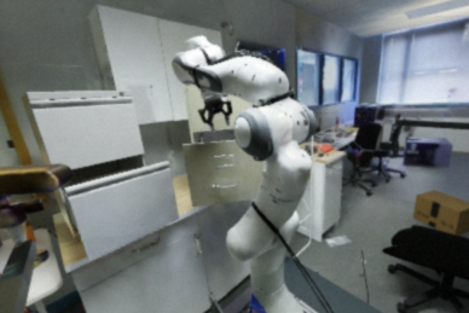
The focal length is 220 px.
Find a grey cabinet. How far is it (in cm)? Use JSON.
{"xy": [113, 185], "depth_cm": 84.6}
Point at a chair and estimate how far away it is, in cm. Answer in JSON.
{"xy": [427, 244], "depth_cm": 148.5}
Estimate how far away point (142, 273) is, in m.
1.128
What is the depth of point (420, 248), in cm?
145.6
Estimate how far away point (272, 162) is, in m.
0.495
